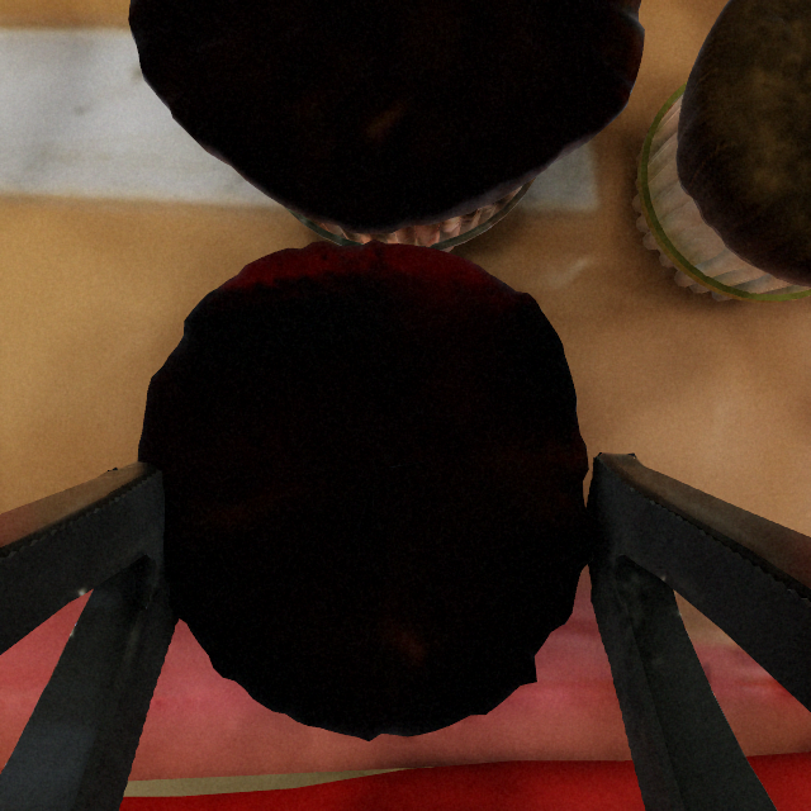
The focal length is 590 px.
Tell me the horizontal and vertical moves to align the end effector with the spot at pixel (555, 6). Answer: Right 2.2cm, up 5.8cm
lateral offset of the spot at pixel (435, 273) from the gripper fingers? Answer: Right 0.6cm
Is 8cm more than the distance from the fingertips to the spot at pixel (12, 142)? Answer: No
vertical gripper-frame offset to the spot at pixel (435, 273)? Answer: Up 2.9cm
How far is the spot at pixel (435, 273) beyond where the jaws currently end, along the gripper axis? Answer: 0.8cm
